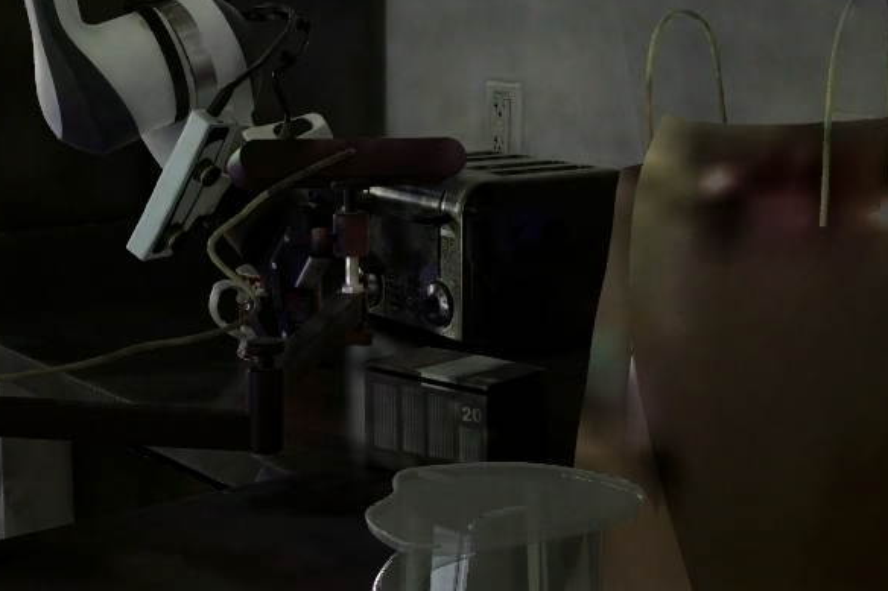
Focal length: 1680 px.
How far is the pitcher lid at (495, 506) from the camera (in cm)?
76.8
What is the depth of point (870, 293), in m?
0.978
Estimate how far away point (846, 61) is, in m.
1.698
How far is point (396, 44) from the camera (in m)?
2.285
